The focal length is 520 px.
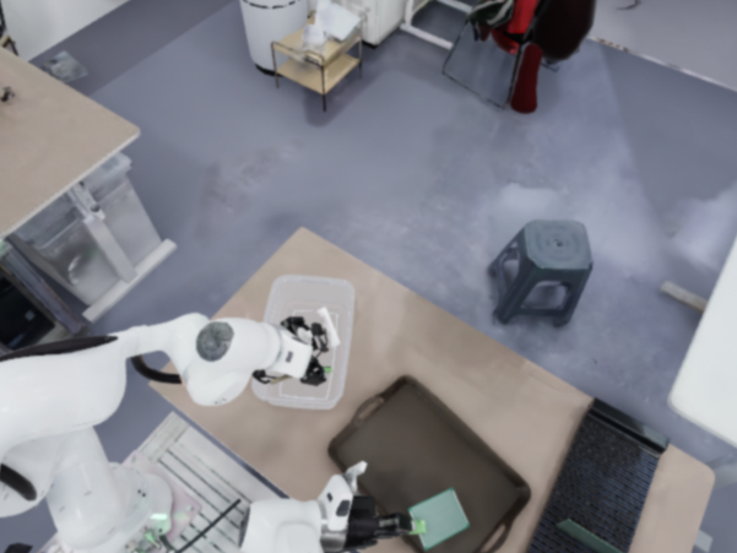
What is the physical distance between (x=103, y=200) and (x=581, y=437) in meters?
1.927

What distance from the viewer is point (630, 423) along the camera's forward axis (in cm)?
119.8

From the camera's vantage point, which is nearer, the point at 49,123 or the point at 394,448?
the point at 394,448

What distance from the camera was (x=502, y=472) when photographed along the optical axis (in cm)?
118.0

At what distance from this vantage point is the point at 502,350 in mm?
1345

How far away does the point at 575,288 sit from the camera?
7.021ft

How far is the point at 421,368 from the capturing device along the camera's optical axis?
1.313 m

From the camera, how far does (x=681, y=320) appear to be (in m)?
2.410

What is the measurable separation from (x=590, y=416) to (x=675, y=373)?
1322 millimetres

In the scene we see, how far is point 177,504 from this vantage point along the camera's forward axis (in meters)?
1.250

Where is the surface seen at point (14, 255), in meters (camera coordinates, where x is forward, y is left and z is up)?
(1.714, 1.167, 0.068)

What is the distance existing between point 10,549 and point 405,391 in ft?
3.015

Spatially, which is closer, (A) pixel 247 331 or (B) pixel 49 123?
(A) pixel 247 331

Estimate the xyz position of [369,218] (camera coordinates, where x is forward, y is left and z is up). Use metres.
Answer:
(2.687, -0.006, 0.295)

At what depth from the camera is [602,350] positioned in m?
2.322

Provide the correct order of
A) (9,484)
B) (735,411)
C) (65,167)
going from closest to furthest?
(9,484)
(735,411)
(65,167)

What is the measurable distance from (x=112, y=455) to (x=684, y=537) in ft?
6.300
